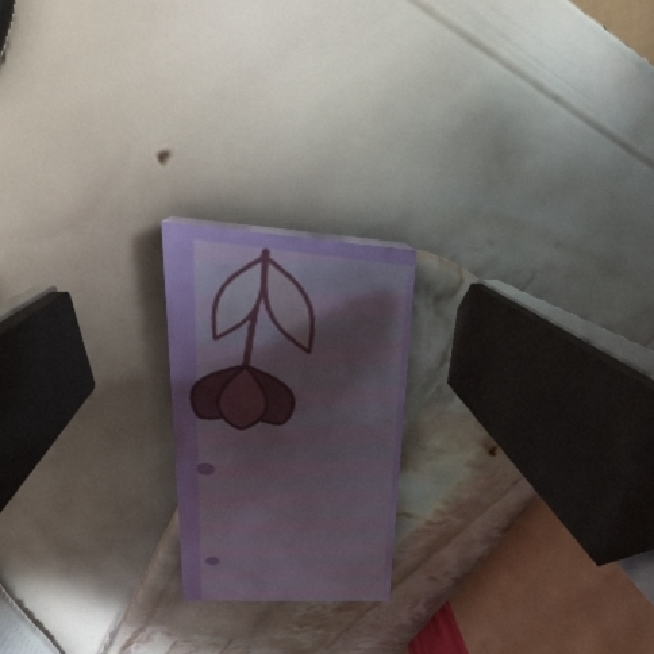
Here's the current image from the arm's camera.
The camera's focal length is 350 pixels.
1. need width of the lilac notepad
7.1 centimetres
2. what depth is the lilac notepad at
10.9 centimetres
